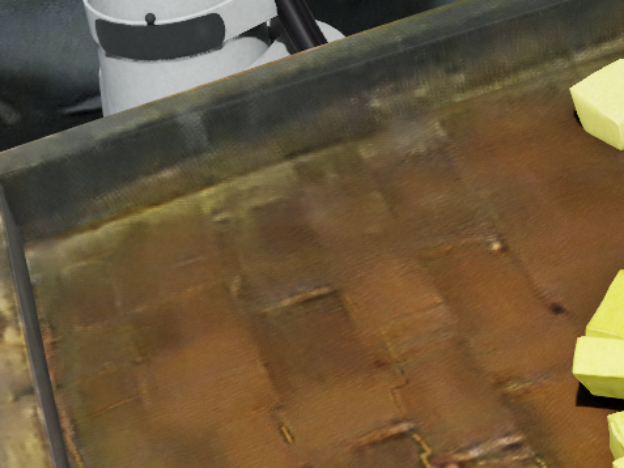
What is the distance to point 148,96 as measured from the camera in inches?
46.90

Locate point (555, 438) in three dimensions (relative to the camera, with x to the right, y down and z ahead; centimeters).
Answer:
(9.8, 8.3, 76.6)

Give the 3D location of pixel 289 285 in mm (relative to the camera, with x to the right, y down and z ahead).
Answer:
(-10, 24, 876)

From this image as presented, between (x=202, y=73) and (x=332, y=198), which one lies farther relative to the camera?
(x=202, y=73)

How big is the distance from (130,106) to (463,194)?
35.8 centimetres

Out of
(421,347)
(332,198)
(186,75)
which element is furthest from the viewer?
(186,75)

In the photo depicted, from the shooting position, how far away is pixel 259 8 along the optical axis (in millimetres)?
1182

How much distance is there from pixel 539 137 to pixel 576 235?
0.276 ft

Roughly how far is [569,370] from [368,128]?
21.4 centimetres

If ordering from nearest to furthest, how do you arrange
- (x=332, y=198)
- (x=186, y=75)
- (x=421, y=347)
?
1. (x=421, y=347)
2. (x=332, y=198)
3. (x=186, y=75)

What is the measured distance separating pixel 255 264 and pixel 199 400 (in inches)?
3.69

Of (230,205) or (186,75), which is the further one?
(186,75)

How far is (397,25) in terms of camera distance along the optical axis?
3.135 feet

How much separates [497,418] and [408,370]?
0.166ft

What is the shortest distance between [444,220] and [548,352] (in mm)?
111

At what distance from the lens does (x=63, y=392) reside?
33.43 inches

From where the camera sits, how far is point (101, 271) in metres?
0.915

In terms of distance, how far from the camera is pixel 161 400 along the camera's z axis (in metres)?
0.830

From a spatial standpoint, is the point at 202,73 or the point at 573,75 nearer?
the point at 573,75

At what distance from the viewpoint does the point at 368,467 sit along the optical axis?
0.773m

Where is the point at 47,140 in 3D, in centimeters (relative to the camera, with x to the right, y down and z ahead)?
(-13.0, -4.6, 93.1)

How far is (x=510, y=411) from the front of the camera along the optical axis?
78.3 cm

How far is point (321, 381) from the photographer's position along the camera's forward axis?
2.685ft
